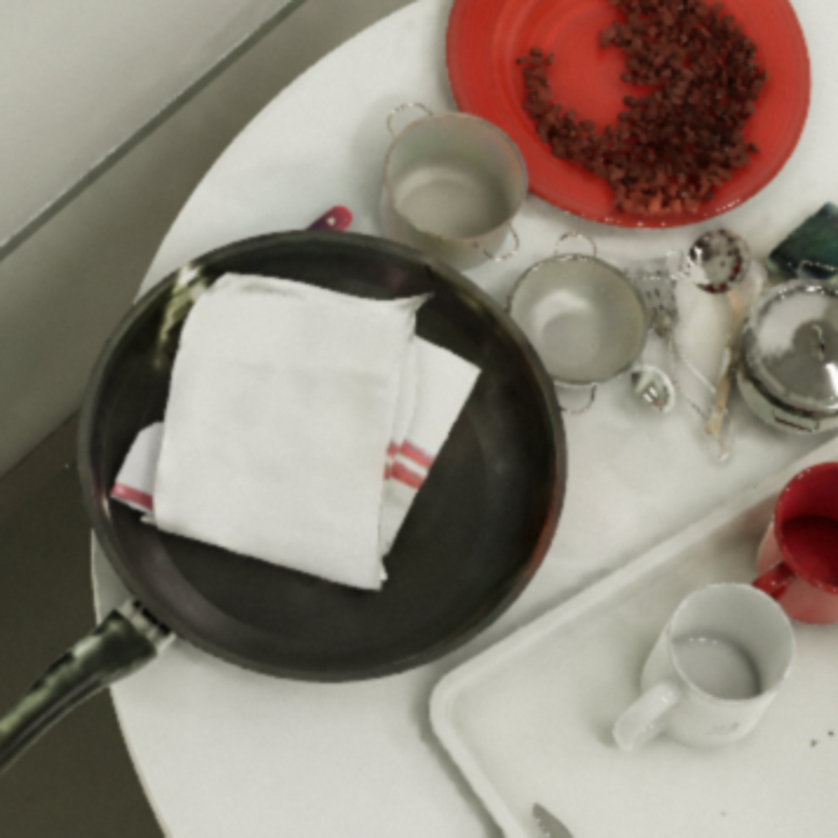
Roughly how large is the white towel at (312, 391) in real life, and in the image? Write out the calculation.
Physical size: about 17.9 cm
Edge pixels: (242, 553), (354, 296)
Size in pixels = sqrt((354 - 242)^2 + (553 - 296)^2) = 280 px
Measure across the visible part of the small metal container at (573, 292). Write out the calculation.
Physical size: about 9.6 cm
Edge pixels: (526, 270), (622, 373)
Size in pixels = sqrt((622 - 526)^2 + (373 - 270)^2) = 141 px
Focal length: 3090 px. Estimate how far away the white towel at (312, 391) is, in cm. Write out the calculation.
Depth = focal length * physical size / size in pixels = 3090 * 17.9 / 280 = 197.5 cm
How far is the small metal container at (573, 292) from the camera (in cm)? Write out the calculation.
Depth = focal length * physical size / size in pixels = 3090 * 9.6 / 141 = 210.4 cm
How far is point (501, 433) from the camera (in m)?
2.053
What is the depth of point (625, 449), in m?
2.075
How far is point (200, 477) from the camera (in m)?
1.952
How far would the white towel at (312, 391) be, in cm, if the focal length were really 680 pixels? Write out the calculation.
Depth = focal length * physical size / size in pixels = 680 * 17.9 / 280 = 43.5 cm
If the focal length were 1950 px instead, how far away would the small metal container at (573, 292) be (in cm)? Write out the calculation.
Depth = focal length * physical size / size in pixels = 1950 * 9.6 / 141 = 132.8 cm
